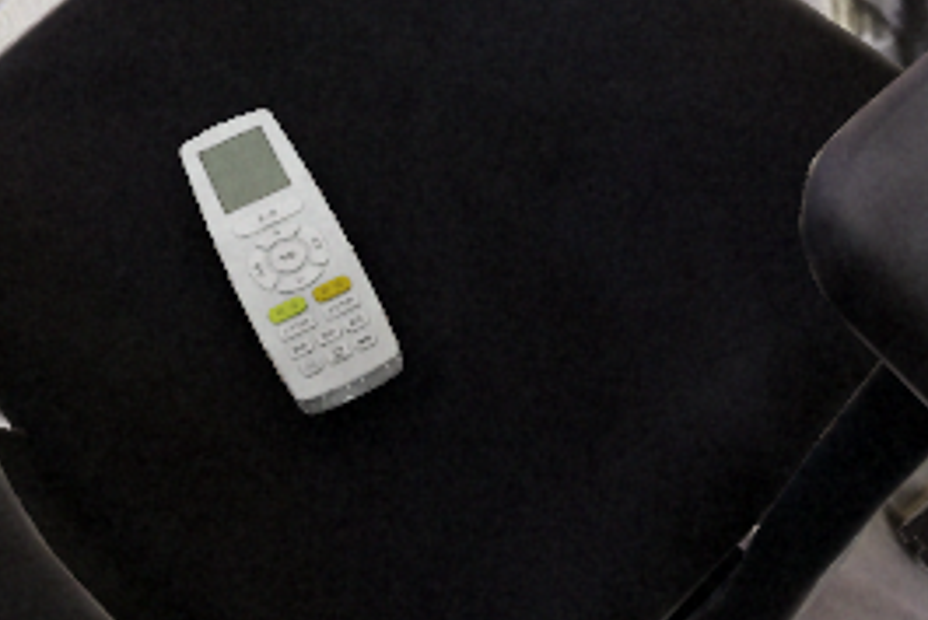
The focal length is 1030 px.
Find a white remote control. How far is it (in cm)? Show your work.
Location: (316, 313)
Edges: (235, 286), (342, 232)
Span in pixels = sqrt((342 - 235)**2 + (286 - 232)**2) = 120 px
Actual span ~ 5.0 cm
Depth = focal length * actual span / span in pixels = 1030 * 5.0 / 120 = 42.9 cm
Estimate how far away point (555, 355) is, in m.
0.426
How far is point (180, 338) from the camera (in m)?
0.429
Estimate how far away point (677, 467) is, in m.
0.404
